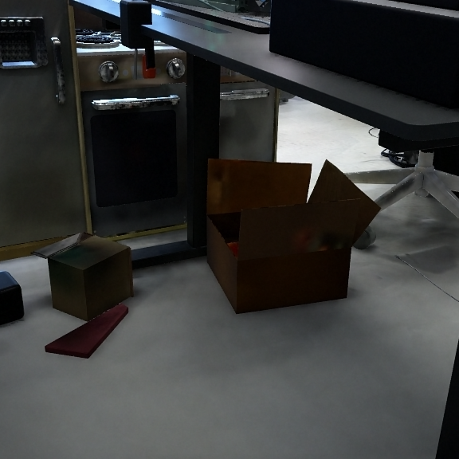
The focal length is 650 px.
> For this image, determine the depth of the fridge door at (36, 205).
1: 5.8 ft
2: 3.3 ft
1
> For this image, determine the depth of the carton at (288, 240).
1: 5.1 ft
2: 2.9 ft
1
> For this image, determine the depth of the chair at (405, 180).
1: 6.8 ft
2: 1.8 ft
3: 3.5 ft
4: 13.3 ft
1
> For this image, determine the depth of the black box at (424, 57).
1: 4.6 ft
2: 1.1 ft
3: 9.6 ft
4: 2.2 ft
4
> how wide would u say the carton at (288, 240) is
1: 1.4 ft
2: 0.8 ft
1
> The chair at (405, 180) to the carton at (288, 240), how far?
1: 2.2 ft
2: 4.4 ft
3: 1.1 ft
1
